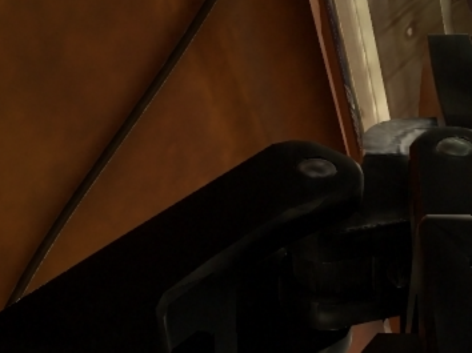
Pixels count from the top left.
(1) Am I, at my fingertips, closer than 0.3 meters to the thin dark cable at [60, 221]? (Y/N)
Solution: Y
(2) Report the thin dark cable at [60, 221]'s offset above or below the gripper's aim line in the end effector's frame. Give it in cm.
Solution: Move 9.9 centimeters down.
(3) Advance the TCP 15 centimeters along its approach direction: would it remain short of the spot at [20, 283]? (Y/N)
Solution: N
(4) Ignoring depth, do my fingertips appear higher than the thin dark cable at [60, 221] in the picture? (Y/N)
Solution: Y.
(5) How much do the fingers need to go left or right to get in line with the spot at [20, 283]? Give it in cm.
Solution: Looks like 11.3 centimeters to the left.
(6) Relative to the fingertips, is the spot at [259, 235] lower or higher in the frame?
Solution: In the frame, the spot at [259, 235] appears lower than the fingertips.
